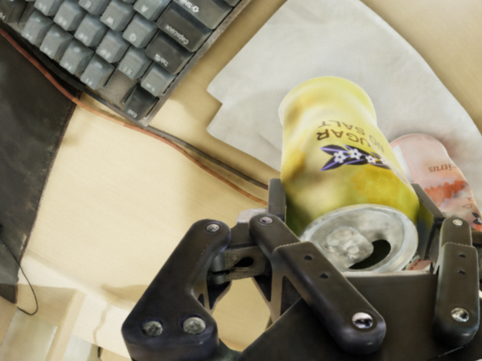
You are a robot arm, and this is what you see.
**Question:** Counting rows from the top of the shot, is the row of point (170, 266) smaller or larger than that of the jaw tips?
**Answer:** larger

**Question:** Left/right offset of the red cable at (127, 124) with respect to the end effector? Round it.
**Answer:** left by 16 centimeters

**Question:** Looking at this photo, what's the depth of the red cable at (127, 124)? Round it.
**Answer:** 26 centimeters

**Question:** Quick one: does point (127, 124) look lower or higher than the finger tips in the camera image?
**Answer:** higher

